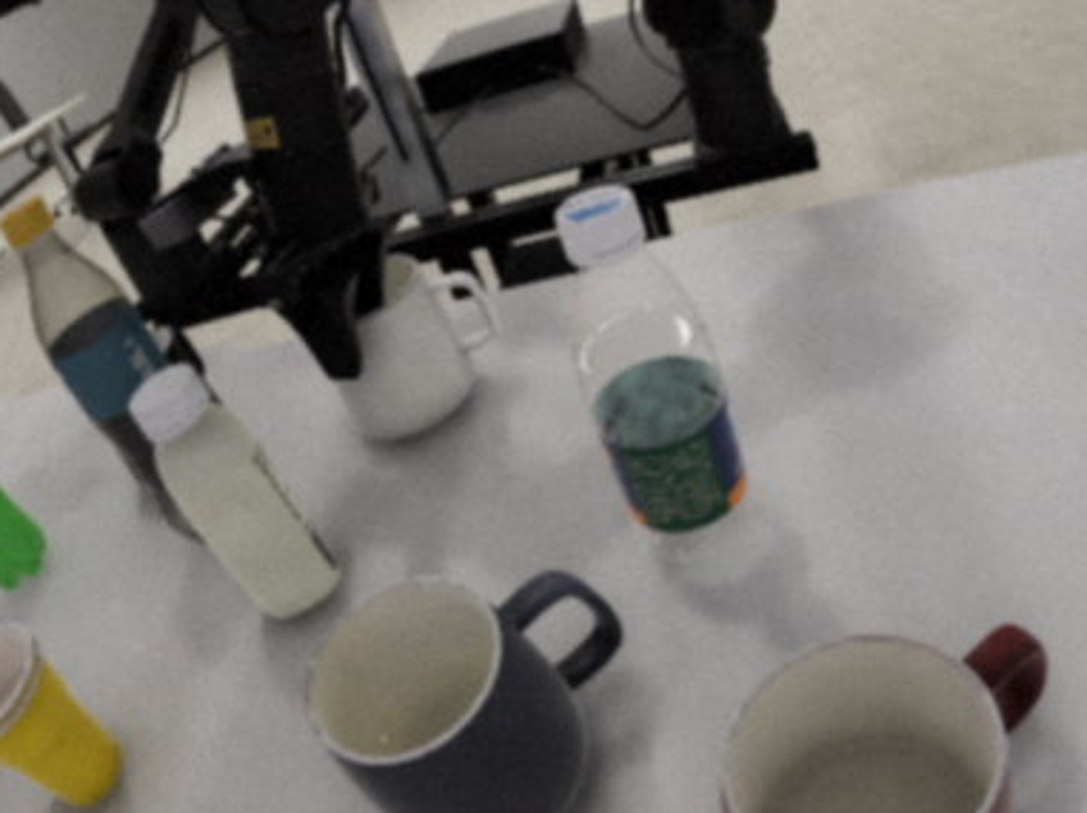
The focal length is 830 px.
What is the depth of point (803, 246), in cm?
58.6
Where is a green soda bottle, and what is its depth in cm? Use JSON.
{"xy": [9, 537], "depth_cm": 46.7}
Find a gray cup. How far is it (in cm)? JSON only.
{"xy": [483, 703], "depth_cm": 24.4}
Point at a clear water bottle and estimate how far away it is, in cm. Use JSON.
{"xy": [660, 460], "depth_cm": 33.7}
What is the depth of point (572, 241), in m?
0.300
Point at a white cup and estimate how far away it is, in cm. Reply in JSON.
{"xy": [423, 366], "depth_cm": 50.5}
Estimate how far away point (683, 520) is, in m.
0.358
